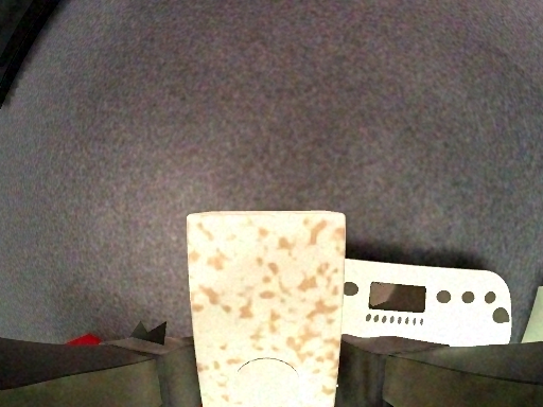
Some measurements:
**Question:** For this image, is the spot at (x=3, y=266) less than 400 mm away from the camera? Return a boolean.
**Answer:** true

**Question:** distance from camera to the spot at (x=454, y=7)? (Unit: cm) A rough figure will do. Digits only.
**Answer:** 12

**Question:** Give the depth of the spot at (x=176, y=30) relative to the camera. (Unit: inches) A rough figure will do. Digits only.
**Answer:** 6

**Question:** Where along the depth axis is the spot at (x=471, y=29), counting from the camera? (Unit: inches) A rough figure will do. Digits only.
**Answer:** 5

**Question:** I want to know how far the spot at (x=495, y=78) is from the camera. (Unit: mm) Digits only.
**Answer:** 122

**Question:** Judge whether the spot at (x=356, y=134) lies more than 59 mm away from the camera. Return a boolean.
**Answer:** true

